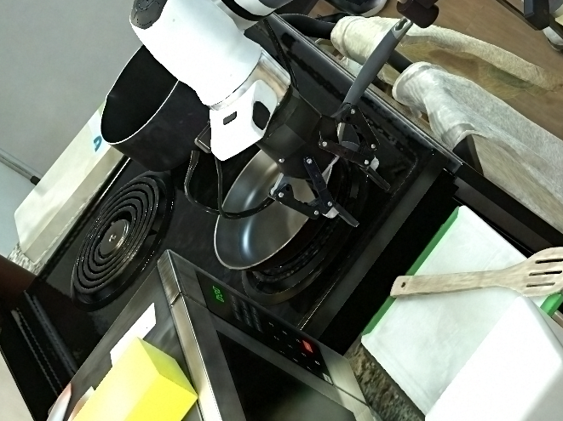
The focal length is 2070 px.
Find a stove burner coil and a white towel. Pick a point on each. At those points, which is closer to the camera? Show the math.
Stove burner coil: pixel (112, 248), depth ≈ 296.6 cm
White towel: pixel (544, 167), depth ≈ 259.6 cm
Compare the depths: 259.6 < 296.6
Closer to the camera: white towel
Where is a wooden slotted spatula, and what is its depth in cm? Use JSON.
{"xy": [514, 277], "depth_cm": 224.7}
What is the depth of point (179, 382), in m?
2.073
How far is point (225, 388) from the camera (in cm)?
208.6
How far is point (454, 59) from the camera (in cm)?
296.1
